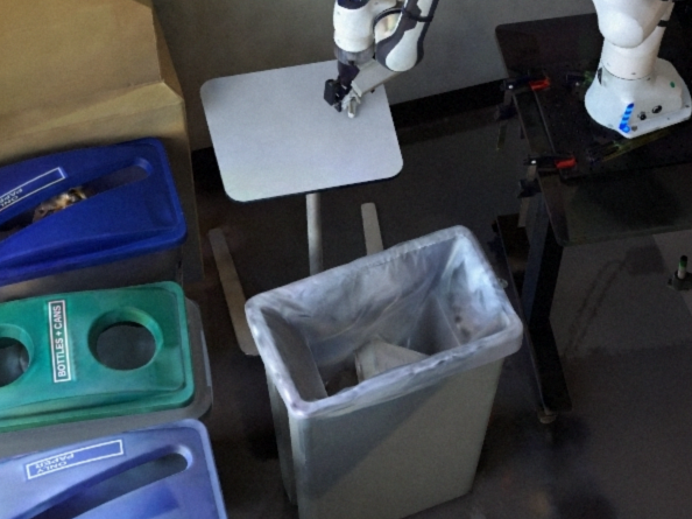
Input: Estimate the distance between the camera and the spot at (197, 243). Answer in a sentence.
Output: The spot at (197, 243) is at a depth of 407 cm.
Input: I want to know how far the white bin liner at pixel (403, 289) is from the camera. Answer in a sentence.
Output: In this image, the depth of the white bin liner at pixel (403, 289) is roughly 334 cm.
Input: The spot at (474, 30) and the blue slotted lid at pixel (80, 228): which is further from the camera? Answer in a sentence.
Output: Looking at the spot at (474, 30) and the blue slotted lid at pixel (80, 228), the one further back is the spot at (474, 30).
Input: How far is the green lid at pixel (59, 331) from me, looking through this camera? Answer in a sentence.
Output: The photo places the green lid at pixel (59, 331) at a depth of 331 cm.
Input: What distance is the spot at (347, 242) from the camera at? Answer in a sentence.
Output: The distance from the camera to the spot at (347, 242) is 428 cm.
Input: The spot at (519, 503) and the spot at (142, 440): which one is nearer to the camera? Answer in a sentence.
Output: The nearer to the camera, of the spot at (519, 503) and the spot at (142, 440), is the spot at (142, 440).
